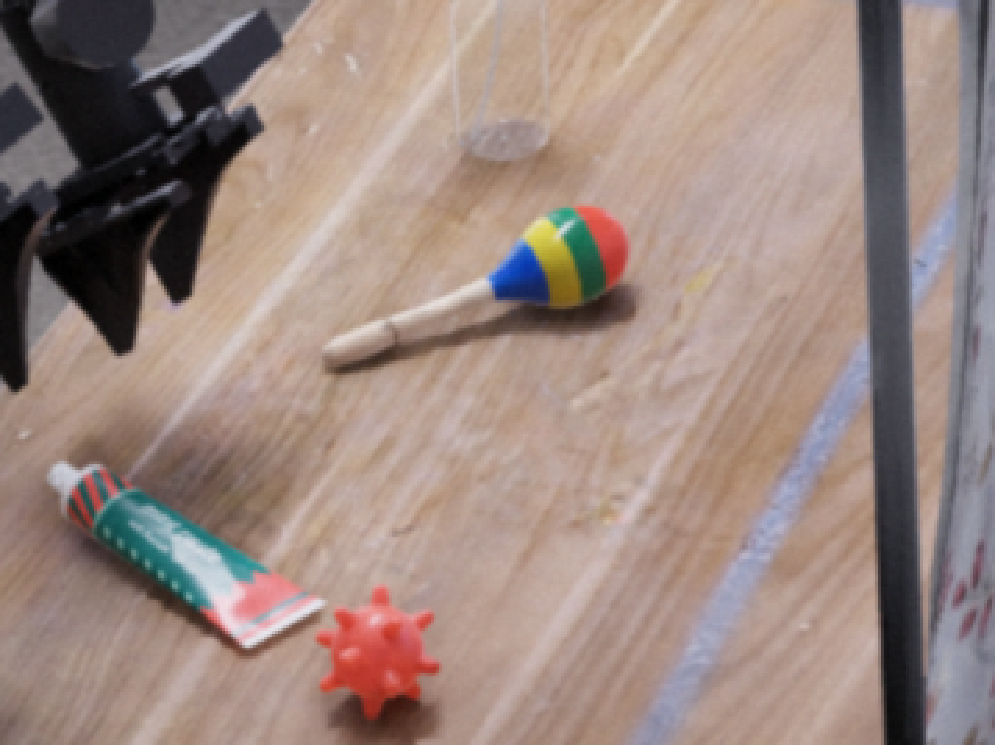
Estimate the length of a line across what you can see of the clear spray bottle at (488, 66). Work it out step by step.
Real span ≈ 5.9 cm
Edges: (450, 66), (547, 66)
Span in the image = 547 - 450 = 97 px
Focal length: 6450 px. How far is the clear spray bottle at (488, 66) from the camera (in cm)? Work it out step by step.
Depth = focal length * real span / span in the image = 6450 * 5.9 / 97 = 392.3 cm
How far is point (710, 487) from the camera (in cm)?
365.3
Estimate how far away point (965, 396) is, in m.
2.761
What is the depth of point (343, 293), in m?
3.848
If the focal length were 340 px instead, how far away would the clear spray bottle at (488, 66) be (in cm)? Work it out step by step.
Depth = focal length * real span / span in the image = 340 * 5.9 / 97 = 20.7 cm
